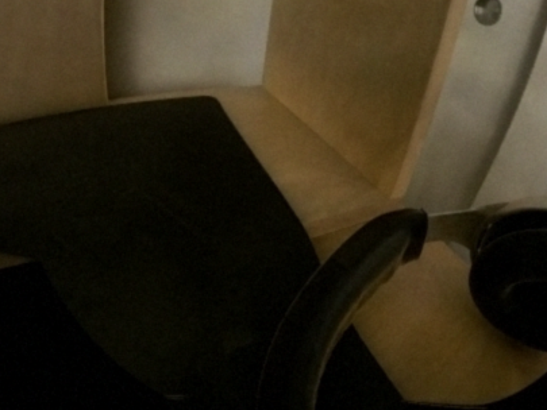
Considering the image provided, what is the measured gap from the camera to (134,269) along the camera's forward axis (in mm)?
161

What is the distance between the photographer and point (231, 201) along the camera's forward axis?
0.21 meters

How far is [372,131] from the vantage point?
237mm

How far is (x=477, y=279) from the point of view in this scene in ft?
0.47

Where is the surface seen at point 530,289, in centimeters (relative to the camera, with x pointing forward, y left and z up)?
(14.1, -14.2, -5.1)

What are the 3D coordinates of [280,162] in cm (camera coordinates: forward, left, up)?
(26.1, -0.5, 3.4)

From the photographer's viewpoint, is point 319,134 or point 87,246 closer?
point 87,246

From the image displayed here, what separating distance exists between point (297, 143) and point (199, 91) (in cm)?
16.0

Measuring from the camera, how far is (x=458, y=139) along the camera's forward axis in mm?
578

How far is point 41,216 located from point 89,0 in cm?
21.1

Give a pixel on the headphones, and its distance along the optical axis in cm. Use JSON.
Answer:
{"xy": [530, 252], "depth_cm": 10.9}

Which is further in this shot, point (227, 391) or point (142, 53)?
point (142, 53)

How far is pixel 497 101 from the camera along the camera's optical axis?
1.557ft

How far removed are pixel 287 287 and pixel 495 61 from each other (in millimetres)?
566

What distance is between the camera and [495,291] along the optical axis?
0.14m

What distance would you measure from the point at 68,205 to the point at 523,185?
1.926 ft

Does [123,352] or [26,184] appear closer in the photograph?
[123,352]

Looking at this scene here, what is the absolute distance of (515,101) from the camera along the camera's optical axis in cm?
44.2
